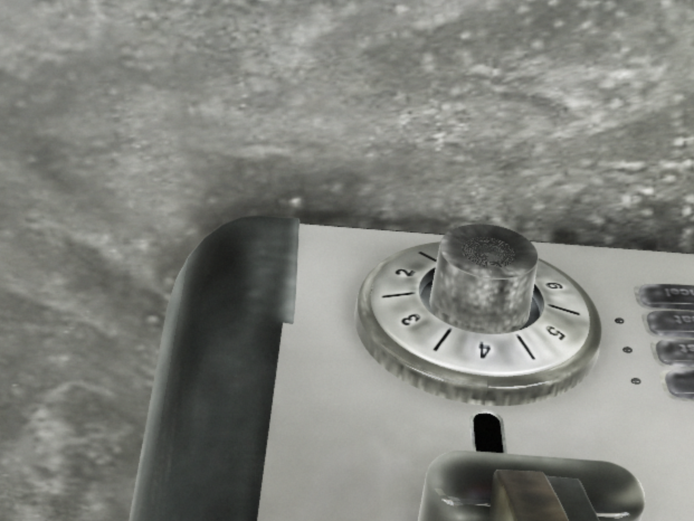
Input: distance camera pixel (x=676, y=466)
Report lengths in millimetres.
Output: 215 millimetres
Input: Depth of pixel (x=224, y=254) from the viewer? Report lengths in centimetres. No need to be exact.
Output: 26 centimetres
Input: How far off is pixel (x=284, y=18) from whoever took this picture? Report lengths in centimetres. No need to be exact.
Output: 26 centimetres
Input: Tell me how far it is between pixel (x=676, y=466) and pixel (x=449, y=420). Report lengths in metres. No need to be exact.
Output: 0.04 metres
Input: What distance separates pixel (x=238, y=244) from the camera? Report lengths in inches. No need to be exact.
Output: 10 inches
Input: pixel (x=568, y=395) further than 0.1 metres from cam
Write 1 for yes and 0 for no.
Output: 1
